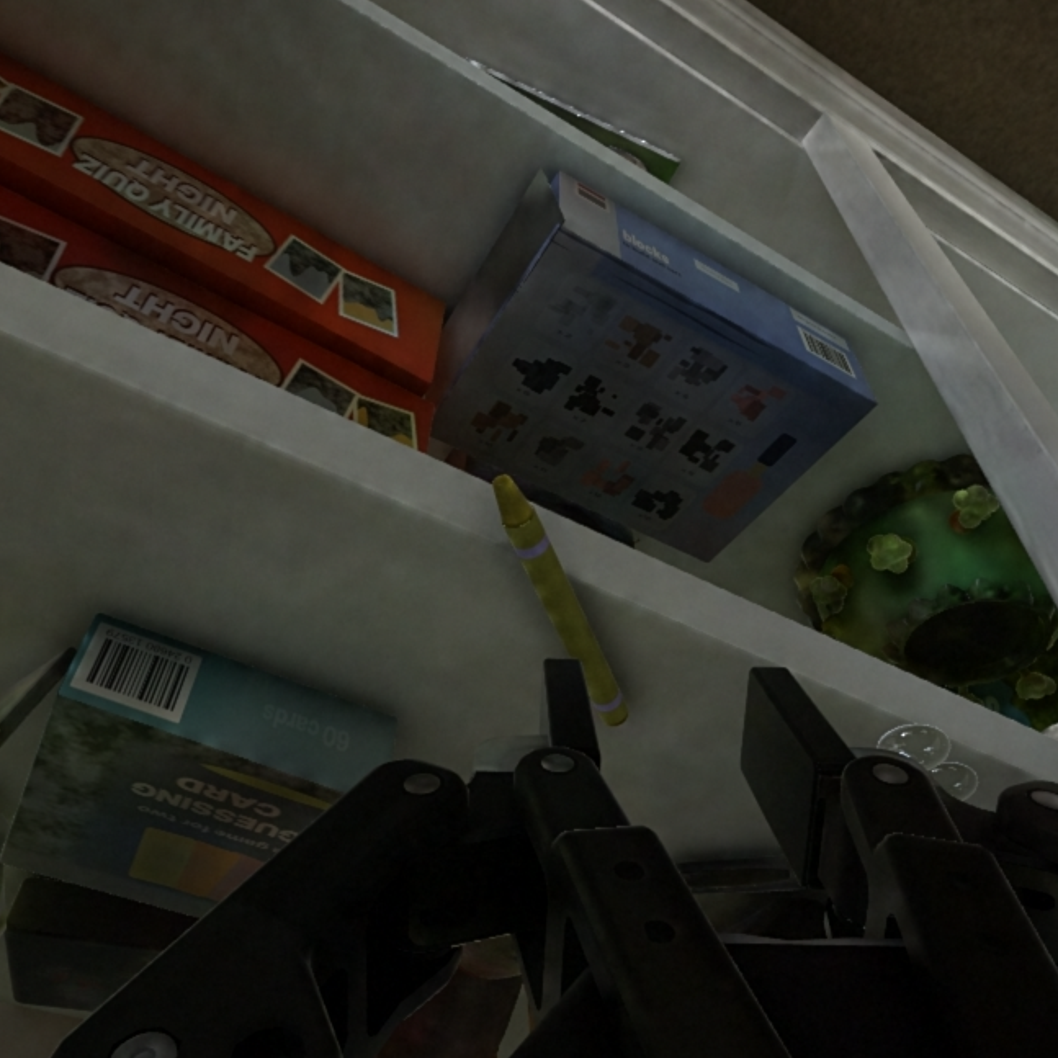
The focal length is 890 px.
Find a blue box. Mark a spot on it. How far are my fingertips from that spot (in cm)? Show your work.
Where the fingertips would meet: pixel (661, 710), depth ≈ 16.9 cm
Blue box: pixel (581, 394), depth ≈ 45.3 cm
Ahead = object depth − fingertip depth = 45.3 − 16.9 = 28.4 cm
Right of the fingertips ≈ 0.7 cm
Down from the fingertips ≈ -8.8 cm
Straight-line distance = √(ahead² + right² + down²) = √(28.4² + 0.7² + (-8.8)²) = 29.7 cm
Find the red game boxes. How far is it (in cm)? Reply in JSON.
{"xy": [169, 226], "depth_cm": 39.8}
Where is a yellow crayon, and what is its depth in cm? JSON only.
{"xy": [535, 555], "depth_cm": 20.0}
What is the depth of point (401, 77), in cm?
41.4
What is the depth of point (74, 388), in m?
0.18
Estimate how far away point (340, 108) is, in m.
0.42
